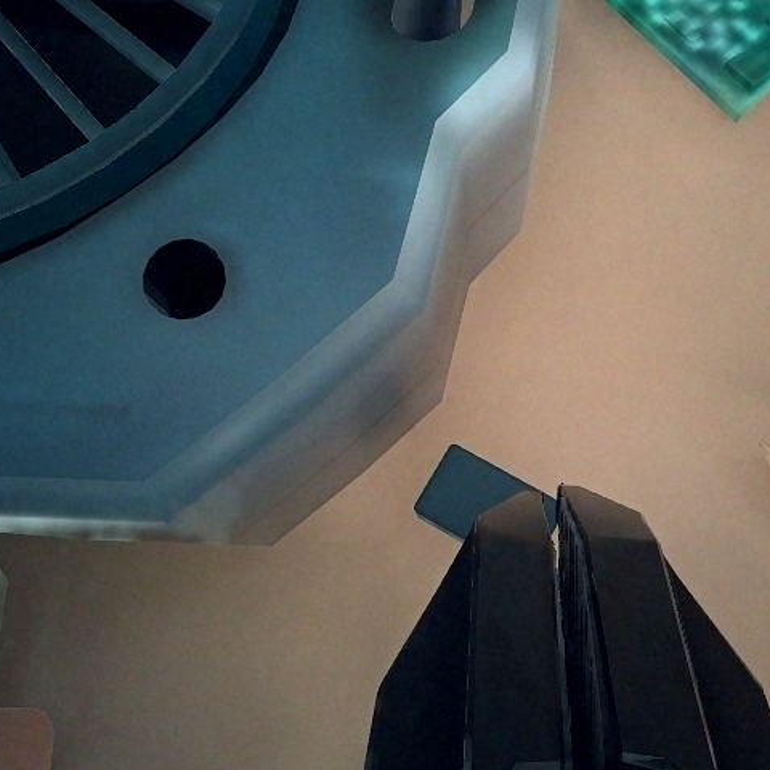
What's the left-right separation from the fingertips to the spot at pixel (101, 26)?
A. 54mm right B. 54mm left
B
What side-to-side motion aligns the claw with the spot at pixel (443, 485) in mm?
17mm left
What's the end-effector-frame vertical offset between the gripper's line and the spot at pixel (101, 26)?
A. 54mm down B. 54mm up
B
Where does the spot at pixel (443, 485) lie vertically with respect to the gripper's line of approach, according to the wrist camera in mm?
8mm down
Say the depth of the spot at pixel (101, 26).
A. 92mm B. 277mm C. 191mm D. 132mm
A
